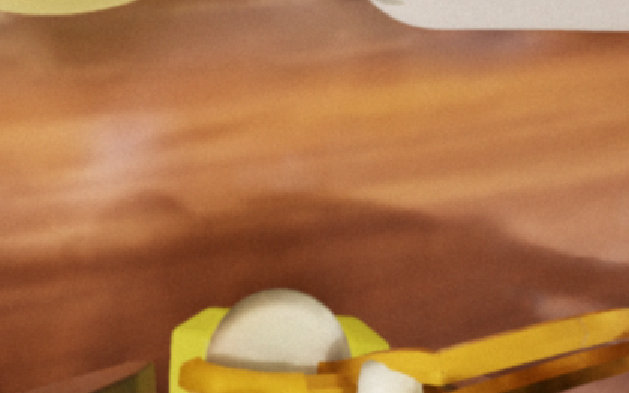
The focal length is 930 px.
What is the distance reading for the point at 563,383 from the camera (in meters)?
0.12

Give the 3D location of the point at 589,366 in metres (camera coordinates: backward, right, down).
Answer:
(-0.121, 0.036, 0.022)

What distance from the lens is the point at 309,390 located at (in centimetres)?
12.3

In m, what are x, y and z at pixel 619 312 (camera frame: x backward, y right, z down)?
(-0.130, 0.043, 0.016)

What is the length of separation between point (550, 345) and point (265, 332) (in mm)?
38

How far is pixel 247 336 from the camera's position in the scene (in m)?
0.13

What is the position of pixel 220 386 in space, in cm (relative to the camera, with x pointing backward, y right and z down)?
(-12.1, -1.2, 2.5)

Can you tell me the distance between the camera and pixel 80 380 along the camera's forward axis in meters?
0.15

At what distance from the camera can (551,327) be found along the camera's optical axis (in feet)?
0.39

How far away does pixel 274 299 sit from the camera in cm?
13.0

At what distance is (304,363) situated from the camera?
12.8 cm

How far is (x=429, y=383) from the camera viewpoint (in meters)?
0.12

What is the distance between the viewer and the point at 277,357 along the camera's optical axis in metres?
0.13
